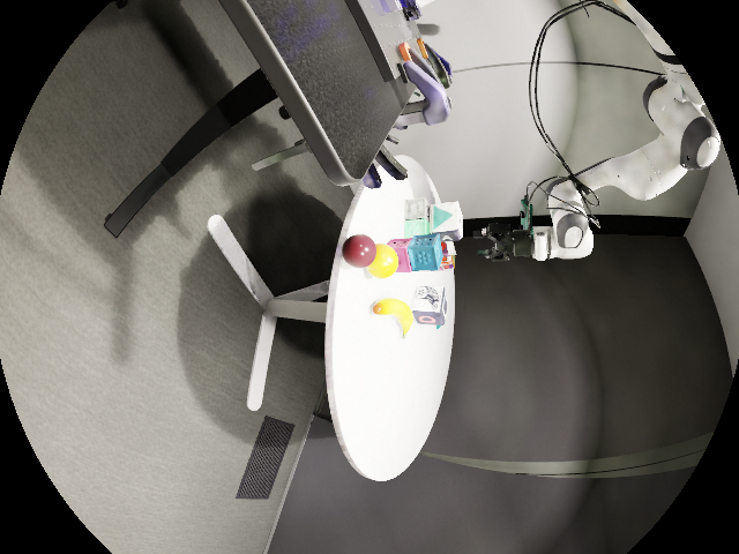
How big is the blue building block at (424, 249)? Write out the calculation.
Real size: about 7.4 cm
Endpoints: (424, 234), (424, 271)
Size in the image = 271 - 234 = 37 px
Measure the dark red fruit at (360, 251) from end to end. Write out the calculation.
Real size: about 5.0 cm
Endpoints: (341, 251), (376, 251)
Size in the image = 376 - 341 = 35 px
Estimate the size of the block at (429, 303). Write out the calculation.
Real size: about 10.3 cm
Endpoints: (427, 324), (432, 285)
Size in the image = sqrt((432 - 427)^2 + (324 - 285)^2) = 39 px
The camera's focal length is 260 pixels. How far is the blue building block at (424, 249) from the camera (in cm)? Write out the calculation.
Distance from the camera = focal length * real size / size in the image = 260 * 7.4 / 37 = 52.0 cm
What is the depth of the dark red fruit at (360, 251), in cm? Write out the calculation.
Distance from the camera = focal length * real size / size in the image = 260 * 5.0 / 35 = 37.1 cm
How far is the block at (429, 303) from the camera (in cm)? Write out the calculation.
Distance from the camera = focal length * real size / size in the image = 260 * 10.3 / 39 = 68.7 cm
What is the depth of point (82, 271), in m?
0.436
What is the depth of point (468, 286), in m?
1.539
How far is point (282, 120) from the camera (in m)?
1.161
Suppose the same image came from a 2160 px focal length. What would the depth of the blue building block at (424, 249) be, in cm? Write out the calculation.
Distance from the camera = focal length * real size / size in the image = 2160 * 7.4 / 37 = 432.0 cm
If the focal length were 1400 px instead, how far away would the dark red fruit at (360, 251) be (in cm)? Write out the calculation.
Distance from the camera = focal length * real size / size in the image = 1400 * 5.0 / 35 = 200.0 cm
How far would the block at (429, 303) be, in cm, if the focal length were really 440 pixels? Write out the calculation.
Distance from the camera = focal length * real size / size in the image = 440 * 10.3 / 39 = 116.2 cm
